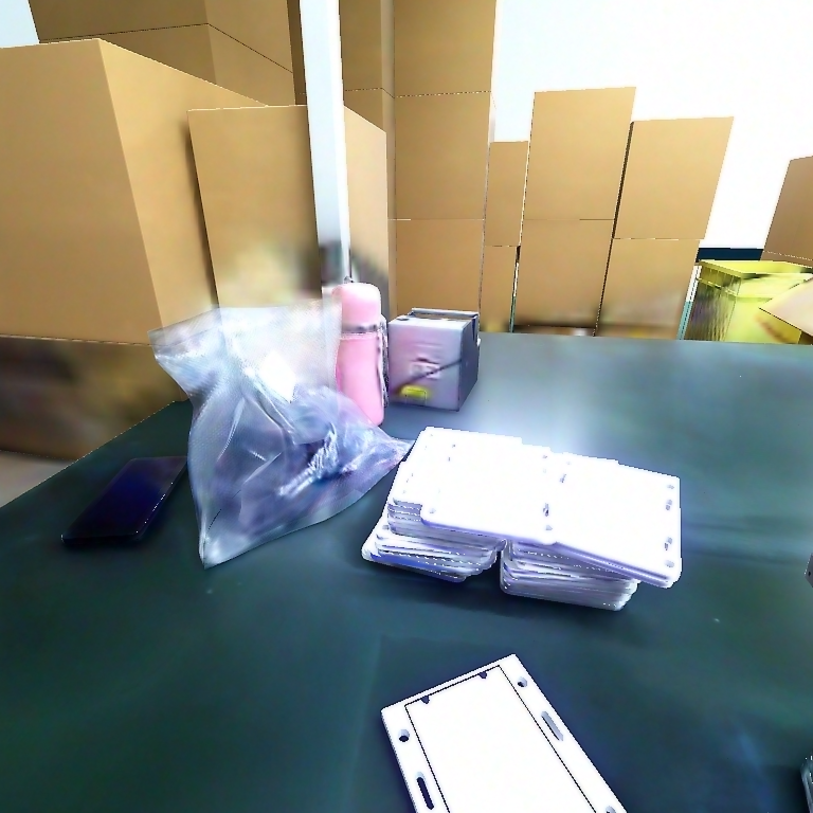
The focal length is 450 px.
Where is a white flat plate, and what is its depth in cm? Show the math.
Position in the image: (494, 722)
Opposite edges: (411, 799), (570, 733)
Span in pixels = √((570 − 411)² + (799 − 733)²) = 172 px
Real span ≈ 10.5 cm
Distance from the camera = focal length × real span / span in pixels = 450 × 10.5 / 172 = 27.5 cm
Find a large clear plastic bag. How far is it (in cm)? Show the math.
Position in the image: (246, 358)
Opposite edges: (227, 304), (316, 522)
Span in pixels = √((316 − 227)² + (522 − 304)²) = 235 px
Real span ≈ 24.4 cm
Distance from the camera = focal length × real span / span in pixels = 450 × 24.4 / 235 = 46.7 cm
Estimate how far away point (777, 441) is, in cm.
66.1
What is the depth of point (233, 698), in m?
0.32
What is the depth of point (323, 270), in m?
0.73
